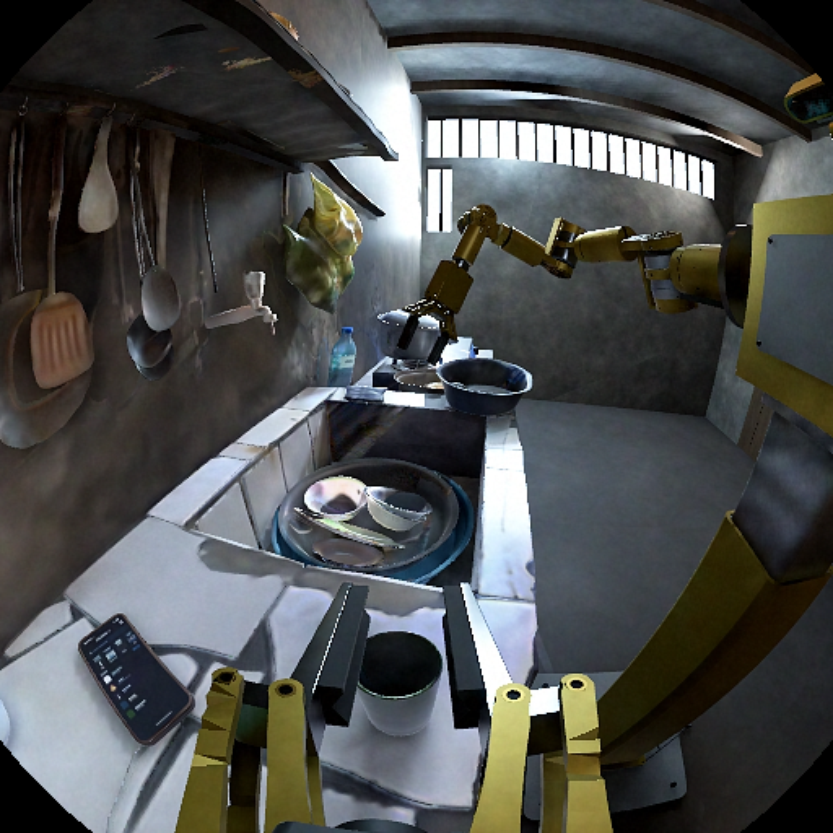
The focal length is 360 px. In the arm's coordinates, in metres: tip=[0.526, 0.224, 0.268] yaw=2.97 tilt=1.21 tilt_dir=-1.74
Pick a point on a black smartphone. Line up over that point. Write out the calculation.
Black smartphone: at (122, 664)
Going straight down, the gripper lands at: (408, 732)
Error right in the picture ≈ -0.308 m
Error up in the picture ≈ 0.002 m
Picture right, in the arm's axes = (cos(yaw), sin(yaw)) = (cos(2.97), sin(2.97)) = (-0.985, 0.171)
Picture up, in the arm's axes = (-sin(yaw), cos(yaw)) = (-0.171, -0.985)
Move = error right · picture right + error up · picture up = -0.308 · (-0.985, 0.171) + 0.002 · (-0.171, -0.985) = (0.303, -0.055) m
New position = tip + move = (0.526, 0.224) + (0.303, -0.055) = (0.829, 0.169) m
Distance to move = √(0.303² + (-0.055)²) = 0.308 m
Lined up before the move (within 0.02 m)? 0.308 ≥ 0.02, so no
